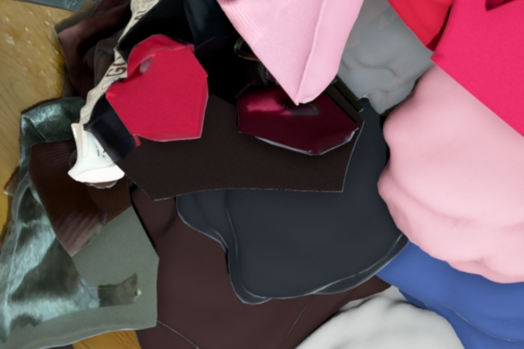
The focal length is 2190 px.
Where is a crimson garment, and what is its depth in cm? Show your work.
Location: (147, 106)
Opposite edges: (148, 138), (167, 36)
Apparent size = √((167 − 148)² + (138 − 36)²) = 104 px
Physical size ≈ 7.6 cm
Depth = focal length × physical size / apparent size = 2190 × 7.6 / 104 = 160.0 cm
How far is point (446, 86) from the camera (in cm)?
158.9
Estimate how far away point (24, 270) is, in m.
1.640
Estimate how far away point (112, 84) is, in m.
1.564
